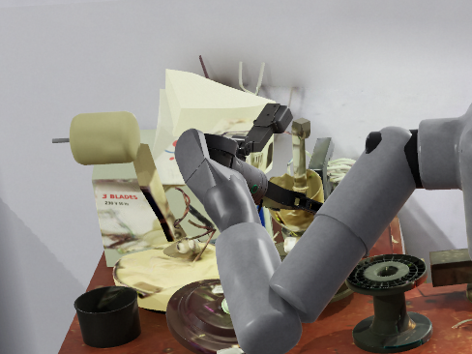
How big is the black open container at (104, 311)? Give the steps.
True size ≈ 10.5 cm
Edges: (79, 324), (138, 309)
Size in the image = √((138 − 79)² + (324 − 309)²) = 61 px
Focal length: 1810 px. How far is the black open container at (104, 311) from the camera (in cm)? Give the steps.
Depth = focal length × true size ÷ size in the image = 1810 × 10.5 ÷ 61 = 311.6 cm
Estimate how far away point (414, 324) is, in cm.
312.5
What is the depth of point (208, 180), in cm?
255.0
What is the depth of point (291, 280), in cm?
240.4
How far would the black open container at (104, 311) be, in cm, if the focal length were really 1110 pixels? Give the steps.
Depth = focal length × true size ÷ size in the image = 1110 × 10.5 ÷ 61 = 191.1 cm
